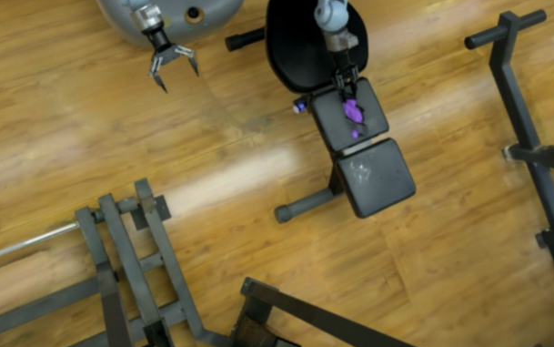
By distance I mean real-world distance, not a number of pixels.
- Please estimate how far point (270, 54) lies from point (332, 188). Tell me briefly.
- Roughly 2.2 ft in a straight line.
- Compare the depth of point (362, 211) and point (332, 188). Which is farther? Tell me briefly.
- Point (332, 188) sits farther back.
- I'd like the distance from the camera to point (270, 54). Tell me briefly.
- 6.1 ft from the camera.
